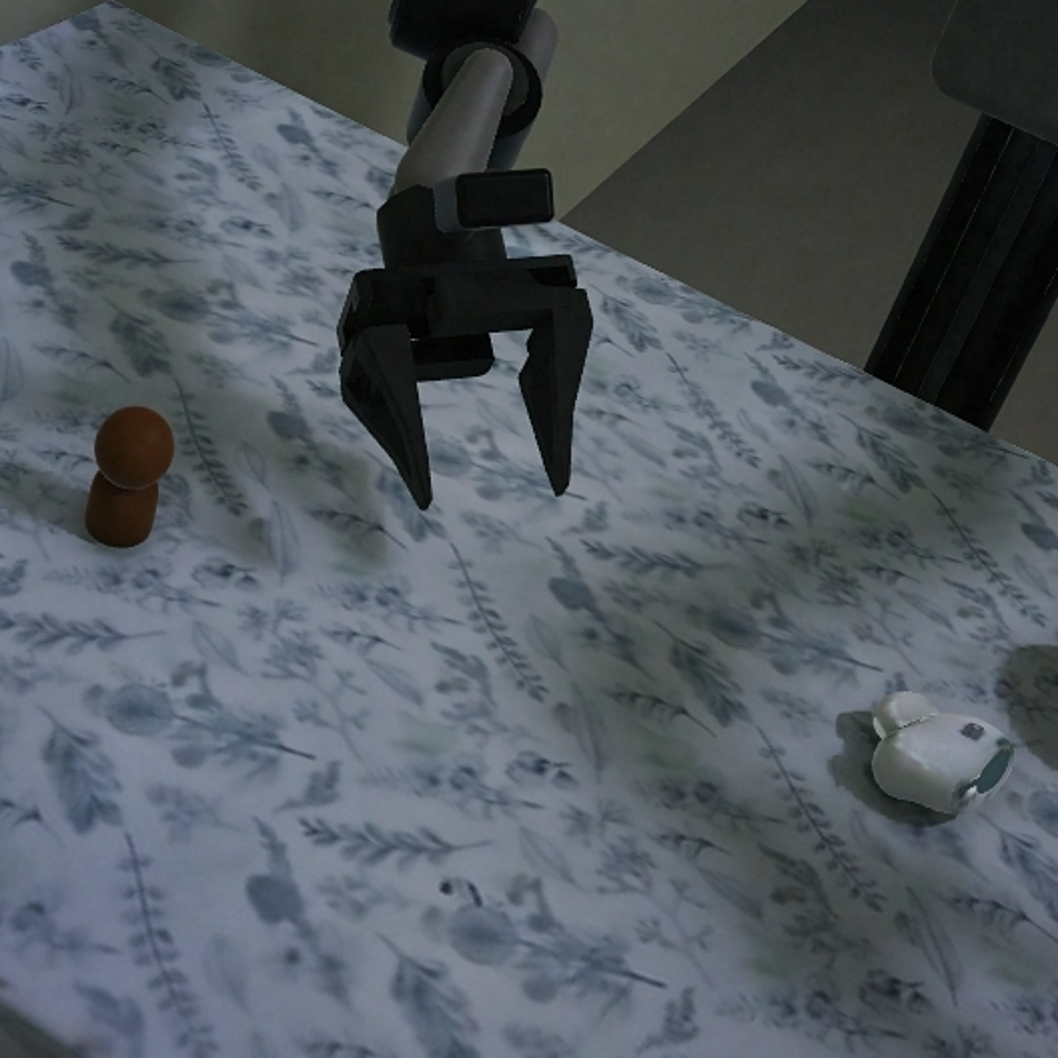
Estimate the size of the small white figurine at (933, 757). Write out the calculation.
Real size ~ 6.0 cm
Opposite edges: (875, 733), (1001, 785)
Size in pixels = sqrt((1001 - 875)**2 + (785 - 733)**2) = 136 px
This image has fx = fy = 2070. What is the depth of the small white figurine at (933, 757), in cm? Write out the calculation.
Depth = focal length * real size / size in pixels = 2070 * 6.0 / 136 = 91.3 cm
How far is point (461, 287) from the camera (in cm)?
92.0
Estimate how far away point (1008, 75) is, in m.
1.271
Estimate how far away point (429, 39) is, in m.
1.003
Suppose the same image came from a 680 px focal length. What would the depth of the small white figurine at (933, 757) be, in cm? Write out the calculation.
Depth = focal length * real size / size in pixels = 680 * 6.0 / 136 = 30.0 cm
